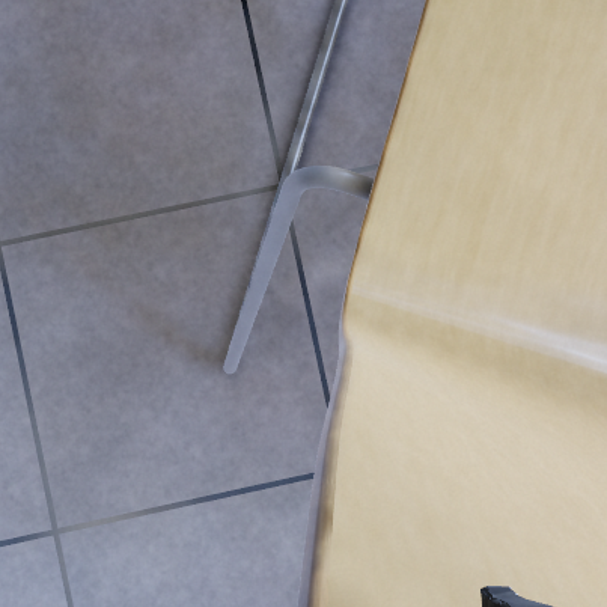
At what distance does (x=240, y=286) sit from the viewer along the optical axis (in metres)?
0.923

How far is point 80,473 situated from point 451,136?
58.4 cm

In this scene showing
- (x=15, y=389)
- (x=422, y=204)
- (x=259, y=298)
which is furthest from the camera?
(x=15, y=389)

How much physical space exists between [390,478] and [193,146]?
741 millimetres

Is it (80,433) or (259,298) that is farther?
(80,433)

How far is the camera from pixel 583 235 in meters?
0.505

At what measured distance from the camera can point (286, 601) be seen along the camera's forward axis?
36.48 inches

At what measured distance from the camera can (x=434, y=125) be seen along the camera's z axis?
49.6 cm

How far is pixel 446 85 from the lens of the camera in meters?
0.493

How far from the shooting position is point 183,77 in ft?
3.014

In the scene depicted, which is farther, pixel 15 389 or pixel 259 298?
pixel 15 389

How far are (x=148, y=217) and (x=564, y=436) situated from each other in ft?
2.000

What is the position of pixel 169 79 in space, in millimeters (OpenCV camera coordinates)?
(-140, -234, 918)

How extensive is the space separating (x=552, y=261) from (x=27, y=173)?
596mm

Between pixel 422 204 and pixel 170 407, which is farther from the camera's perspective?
pixel 170 407

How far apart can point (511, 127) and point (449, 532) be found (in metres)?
0.337

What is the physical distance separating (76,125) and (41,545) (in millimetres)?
431

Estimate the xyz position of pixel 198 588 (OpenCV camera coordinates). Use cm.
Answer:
(-10.8, 29.0, 92.1)

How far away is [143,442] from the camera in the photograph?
0.917m

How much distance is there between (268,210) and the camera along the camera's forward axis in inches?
36.38

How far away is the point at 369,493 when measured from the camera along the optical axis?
0.204m

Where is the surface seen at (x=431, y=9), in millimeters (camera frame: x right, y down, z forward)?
(71, -162, 488)

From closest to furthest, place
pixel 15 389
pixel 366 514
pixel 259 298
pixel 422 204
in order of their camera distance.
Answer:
pixel 366 514, pixel 422 204, pixel 259 298, pixel 15 389
